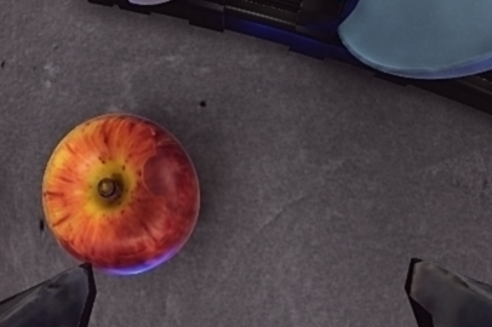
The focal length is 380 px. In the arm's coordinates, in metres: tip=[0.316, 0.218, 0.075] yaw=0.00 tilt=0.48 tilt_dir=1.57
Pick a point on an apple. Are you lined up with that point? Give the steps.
Apple: at (132, 167)
Spot straight below the gripper: (241, 262)
Error right in the image ≈ -0.045 m
Error up in the image ≈ 0.041 m
Image right, in the arm's axes = (cos(yaw), sin(yaw)) = (cos(0.00), sin(0.00)) = (1.000, 0.000)
Image up, in the arm's axes = (-sin(yaw), cos(yaw)) = (0.000, 1.000)
Move = error right × image right + error up × image up = -0.045 × (1.000, 0.000) + 0.041 × (0.000, 1.000) = (-0.045, 0.041) m
Goal = tip + move = (0.316, 0.218) + (-0.045, 0.041) = (0.271, 0.259) m
Length of the move = √((-0.045)² + 0.041²) = 0.061 m
Lined up (within 0.02 m)? 0.061 ≥ 0.02, so no
